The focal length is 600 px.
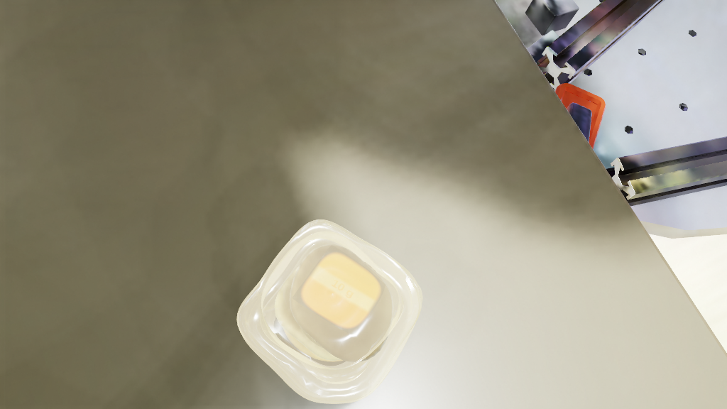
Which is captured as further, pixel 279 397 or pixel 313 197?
pixel 313 197

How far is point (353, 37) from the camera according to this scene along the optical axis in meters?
0.20

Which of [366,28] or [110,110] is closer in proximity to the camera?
[110,110]

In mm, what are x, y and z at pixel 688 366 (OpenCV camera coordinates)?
(94, 47, 173)

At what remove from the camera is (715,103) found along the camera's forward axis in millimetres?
338

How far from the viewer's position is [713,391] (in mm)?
171

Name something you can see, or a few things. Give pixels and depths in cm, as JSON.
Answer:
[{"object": "clear plastic container", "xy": [369, 306], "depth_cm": 14.1}]

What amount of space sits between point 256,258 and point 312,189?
0.03m

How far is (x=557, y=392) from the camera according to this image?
0.17 metres

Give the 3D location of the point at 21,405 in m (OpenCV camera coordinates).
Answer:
(-0.083, 0.049, 0.146)

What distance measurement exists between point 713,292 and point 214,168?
260mm

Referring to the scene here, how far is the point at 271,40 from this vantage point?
200 mm

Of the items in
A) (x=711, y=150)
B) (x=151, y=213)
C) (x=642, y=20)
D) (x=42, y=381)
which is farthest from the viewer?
(x=642, y=20)

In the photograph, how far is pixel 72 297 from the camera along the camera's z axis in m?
0.16

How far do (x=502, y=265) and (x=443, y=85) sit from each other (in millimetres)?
64

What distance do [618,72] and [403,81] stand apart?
192 millimetres

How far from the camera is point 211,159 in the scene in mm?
179

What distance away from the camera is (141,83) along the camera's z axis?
187mm
